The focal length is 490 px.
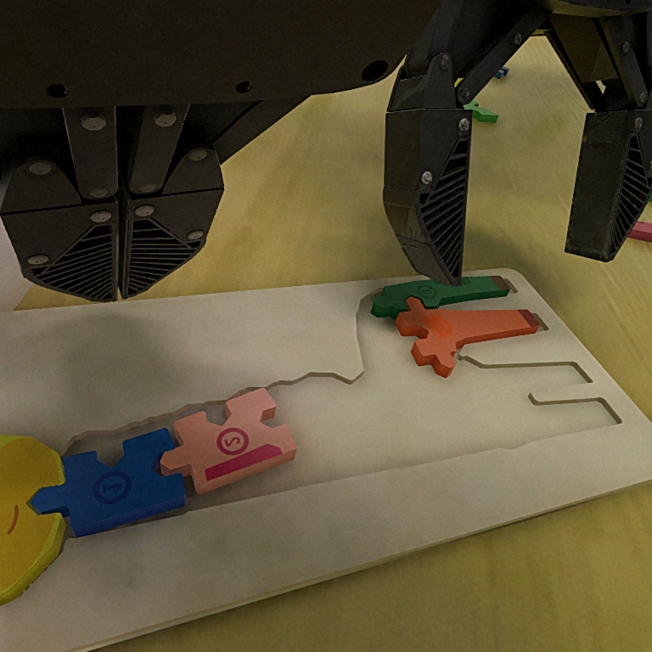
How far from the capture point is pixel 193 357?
0.667 feet

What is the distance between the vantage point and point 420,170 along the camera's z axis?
0.187 metres

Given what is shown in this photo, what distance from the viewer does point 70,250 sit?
0.131 meters

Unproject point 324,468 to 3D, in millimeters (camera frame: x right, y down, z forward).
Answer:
(0, 52, 180)

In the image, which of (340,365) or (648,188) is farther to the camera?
(648,188)

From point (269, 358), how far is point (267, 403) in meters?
0.027

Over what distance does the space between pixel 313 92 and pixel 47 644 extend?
0.147 m

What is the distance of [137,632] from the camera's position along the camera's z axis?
0.443ft

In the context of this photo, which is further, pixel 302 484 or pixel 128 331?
pixel 128 331

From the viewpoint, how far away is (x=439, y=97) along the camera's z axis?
18.1 cm

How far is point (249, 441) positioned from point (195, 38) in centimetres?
13.8

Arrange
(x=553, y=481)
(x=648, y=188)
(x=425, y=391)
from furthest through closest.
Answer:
(x=648, y=188) → (x=425, y=391) → (x=553, y=481)

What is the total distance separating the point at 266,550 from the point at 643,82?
0.808 feet

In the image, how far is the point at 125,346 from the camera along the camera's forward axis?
0.662ft

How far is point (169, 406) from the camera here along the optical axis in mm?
185

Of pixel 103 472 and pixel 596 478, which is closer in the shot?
pixel 103 472

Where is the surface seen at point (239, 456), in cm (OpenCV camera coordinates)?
(-3.0, 4.5, 17.0)

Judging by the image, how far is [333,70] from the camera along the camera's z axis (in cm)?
7.5

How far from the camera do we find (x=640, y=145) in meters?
0.230

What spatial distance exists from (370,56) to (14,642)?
0.159 meters

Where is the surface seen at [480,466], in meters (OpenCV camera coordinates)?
(0.059, 0.053, 0.188)

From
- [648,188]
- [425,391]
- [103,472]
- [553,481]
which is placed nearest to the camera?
[103,472]
